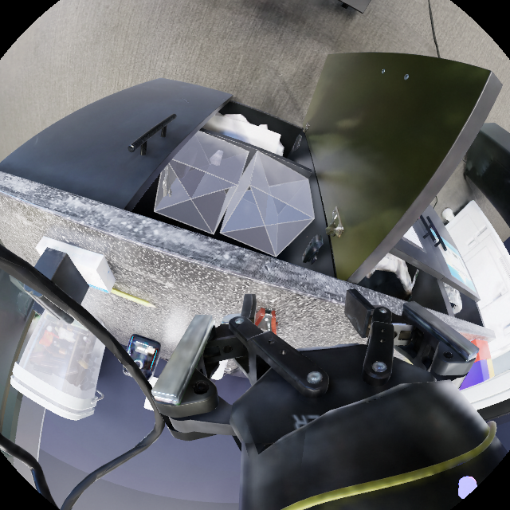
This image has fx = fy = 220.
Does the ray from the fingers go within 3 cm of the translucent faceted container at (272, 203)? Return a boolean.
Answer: false
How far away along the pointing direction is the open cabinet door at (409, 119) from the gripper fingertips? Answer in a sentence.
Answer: Measured along the approach axis, the fingertips are short of the open cabinet door at (409, 119) by 4.6 cm.
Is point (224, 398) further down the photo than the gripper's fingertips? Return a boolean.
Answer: True.
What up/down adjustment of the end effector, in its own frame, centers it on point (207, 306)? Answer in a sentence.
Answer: In the gripper frame, the vertical correction needed to align with point (207, 306) is 5.5 cm down.
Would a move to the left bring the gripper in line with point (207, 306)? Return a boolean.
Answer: true
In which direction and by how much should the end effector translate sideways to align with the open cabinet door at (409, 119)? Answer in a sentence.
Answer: Measured sideways from the fingers, the position of the open cabinet door at (409, 119) is 13.3 cm right.
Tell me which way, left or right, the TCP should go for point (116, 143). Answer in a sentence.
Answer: Aligning the TCP with point (116, 143) requires a shift to the left.
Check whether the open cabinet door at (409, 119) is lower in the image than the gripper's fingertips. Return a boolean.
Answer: False.
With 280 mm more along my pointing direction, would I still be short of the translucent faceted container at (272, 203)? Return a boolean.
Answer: true
